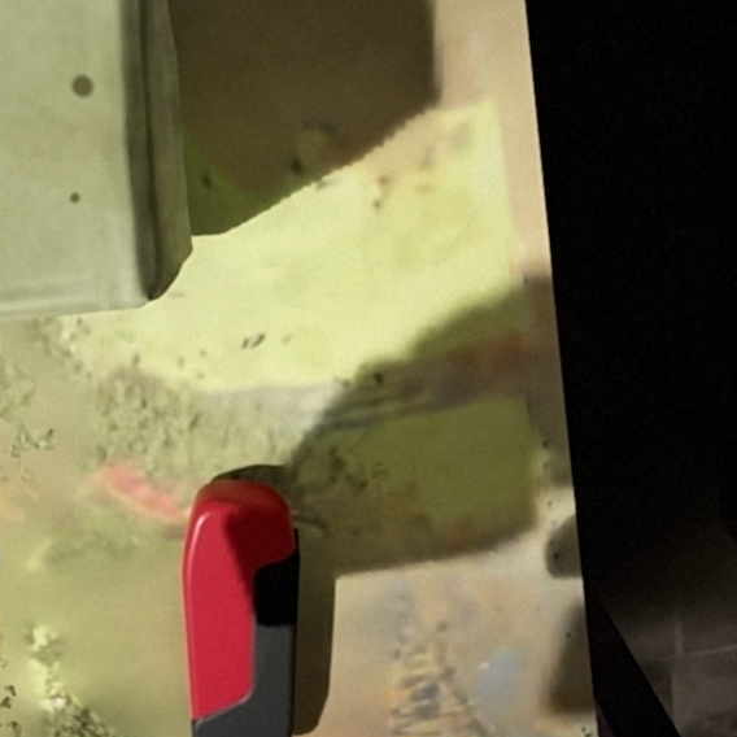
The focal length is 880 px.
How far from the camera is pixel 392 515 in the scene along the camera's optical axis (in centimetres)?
25.4

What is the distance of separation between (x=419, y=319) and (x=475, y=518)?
2.50 inches

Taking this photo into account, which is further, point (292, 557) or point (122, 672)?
point (122, 672)

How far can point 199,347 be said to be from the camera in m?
0.228

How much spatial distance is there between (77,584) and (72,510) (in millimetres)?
25

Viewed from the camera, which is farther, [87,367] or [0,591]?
[0,591]

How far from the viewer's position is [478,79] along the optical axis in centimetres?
21.2

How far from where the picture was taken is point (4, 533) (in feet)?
0.792

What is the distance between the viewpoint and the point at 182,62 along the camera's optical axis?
20.2cm

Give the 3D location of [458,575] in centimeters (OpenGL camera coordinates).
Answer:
(2.6, -6.2, -26.5)

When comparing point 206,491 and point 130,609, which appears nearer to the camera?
point 206,491

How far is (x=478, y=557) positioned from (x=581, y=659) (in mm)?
53

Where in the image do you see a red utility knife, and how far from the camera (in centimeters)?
[253, 727], 25.6 centimeters

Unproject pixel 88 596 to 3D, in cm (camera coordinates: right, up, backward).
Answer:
(-8.3, -6.8, -25.2)

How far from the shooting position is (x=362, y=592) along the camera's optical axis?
263 millimetres

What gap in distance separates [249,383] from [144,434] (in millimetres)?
33

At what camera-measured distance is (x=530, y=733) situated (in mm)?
291

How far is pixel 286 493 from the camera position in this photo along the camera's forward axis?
0.247 metres
